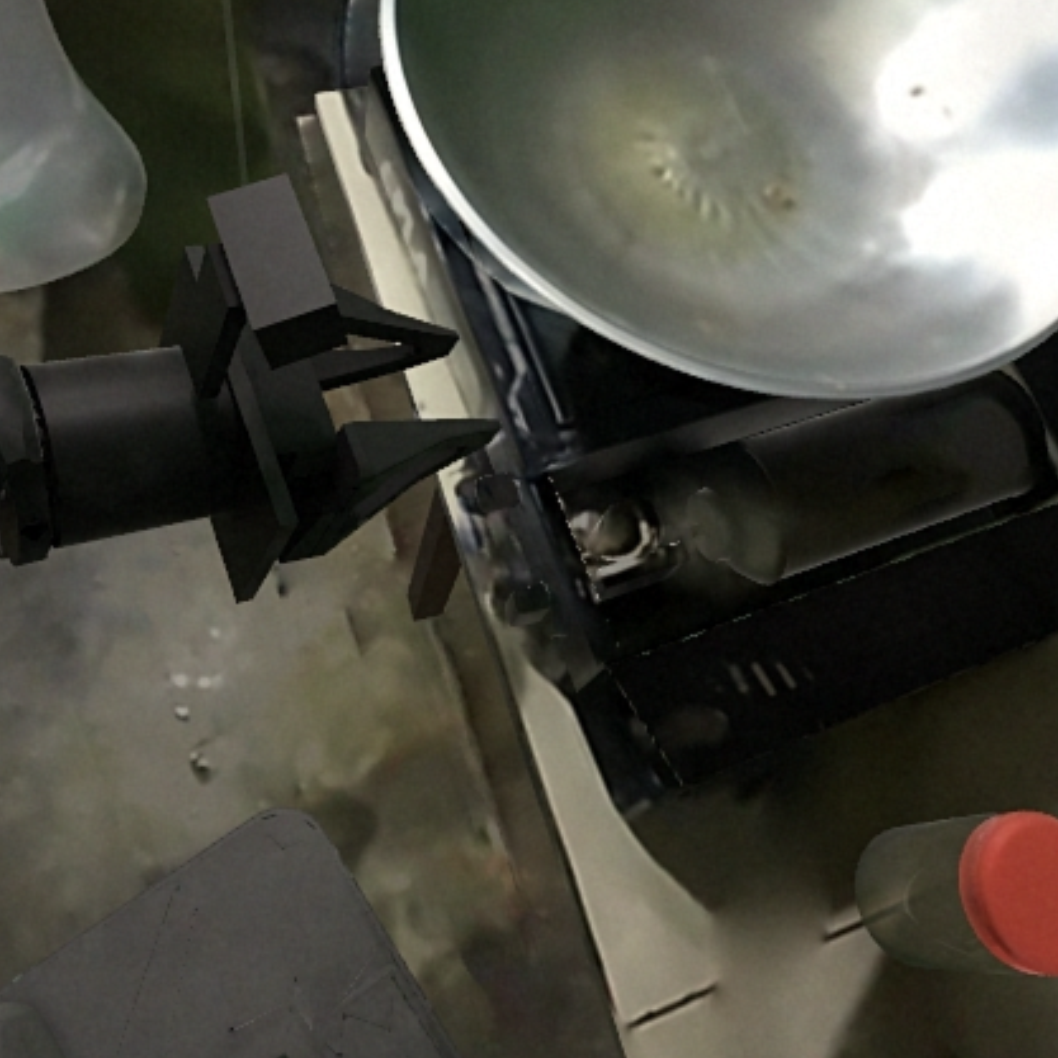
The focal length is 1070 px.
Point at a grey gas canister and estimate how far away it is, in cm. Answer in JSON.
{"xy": [795, 521], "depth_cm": 46.3}
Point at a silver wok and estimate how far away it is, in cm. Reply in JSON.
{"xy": [835, 26], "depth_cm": 55.3}
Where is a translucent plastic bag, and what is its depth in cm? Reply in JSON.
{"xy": [13, 216], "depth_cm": 93.6}
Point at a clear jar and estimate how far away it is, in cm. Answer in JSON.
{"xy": [912, 932], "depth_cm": 43.4}
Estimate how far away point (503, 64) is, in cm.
49.5
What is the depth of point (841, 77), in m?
0.55
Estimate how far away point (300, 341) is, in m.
0.28
